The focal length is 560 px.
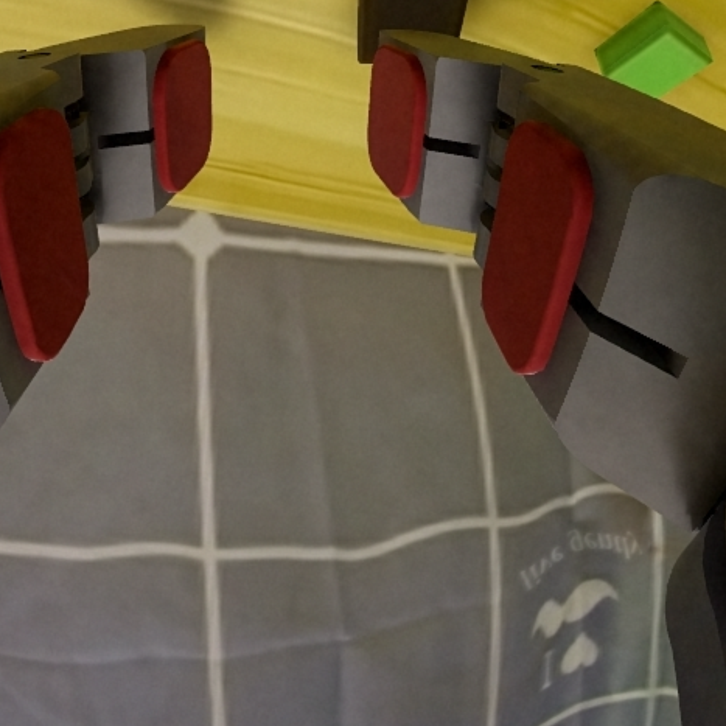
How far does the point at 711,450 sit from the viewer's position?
53mm

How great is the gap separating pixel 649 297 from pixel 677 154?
0.014 m

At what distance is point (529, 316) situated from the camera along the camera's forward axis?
0.068m

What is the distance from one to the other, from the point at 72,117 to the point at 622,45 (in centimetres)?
16.1

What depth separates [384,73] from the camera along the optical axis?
0.362ft

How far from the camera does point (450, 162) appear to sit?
10.2 centimetres

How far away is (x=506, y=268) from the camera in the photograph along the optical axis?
74mm

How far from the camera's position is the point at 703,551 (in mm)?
47

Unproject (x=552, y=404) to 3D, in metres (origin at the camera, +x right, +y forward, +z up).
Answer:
(0.023, 0.068, -0.006)

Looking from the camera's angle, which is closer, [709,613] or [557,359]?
[709,613]

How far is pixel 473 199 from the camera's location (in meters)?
0.106

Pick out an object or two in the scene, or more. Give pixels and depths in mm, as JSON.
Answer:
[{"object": "small green block", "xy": [670, 47], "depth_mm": 139}]

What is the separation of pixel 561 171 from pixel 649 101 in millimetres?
29

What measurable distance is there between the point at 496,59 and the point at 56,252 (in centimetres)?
8.4

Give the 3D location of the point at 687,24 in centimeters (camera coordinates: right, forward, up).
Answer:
(11.2, 13.9, 10.0)

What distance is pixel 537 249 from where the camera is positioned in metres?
0.064

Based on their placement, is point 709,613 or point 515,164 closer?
point 709,613

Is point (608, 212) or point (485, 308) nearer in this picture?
point (608, 212)
